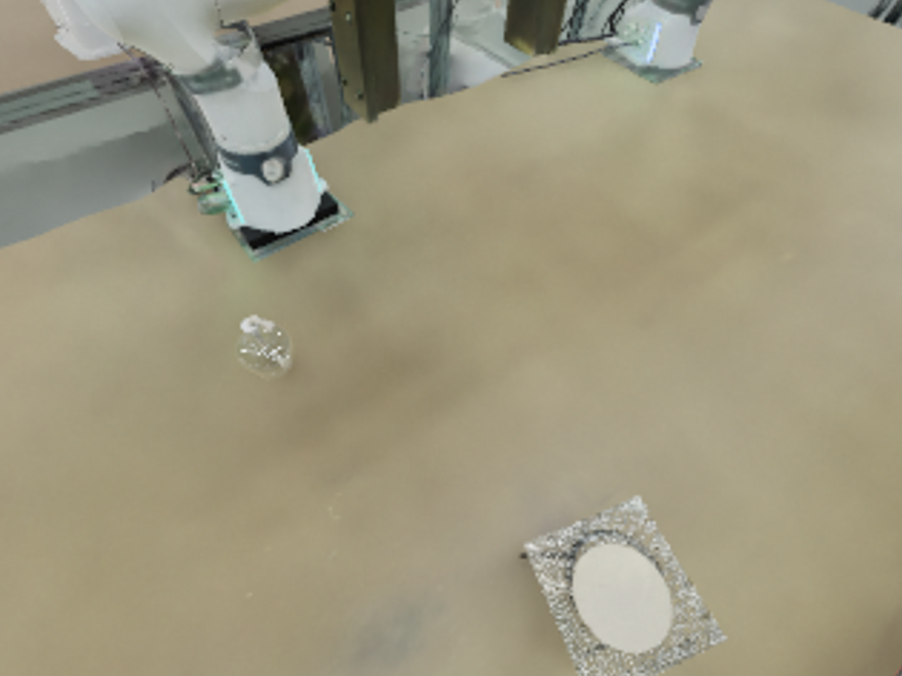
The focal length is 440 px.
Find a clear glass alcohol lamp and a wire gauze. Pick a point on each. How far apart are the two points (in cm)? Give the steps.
Clear glass alcohol lamp: at (267, 362), depth ≈ 57.6 cm
Wire gauze: at (625, 588), depth ≈ 37.6 cm
Offset across the image ≈ 43.0 cm
Depth offset = 57.6 - 37.6 = 20.0 cm
Total distance = √(offset across the image² + depth offset²) = √(43.0² + 20.0²) = 47.4 cm
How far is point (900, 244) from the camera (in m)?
0.778
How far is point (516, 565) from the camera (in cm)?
50.7
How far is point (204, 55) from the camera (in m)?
0.522
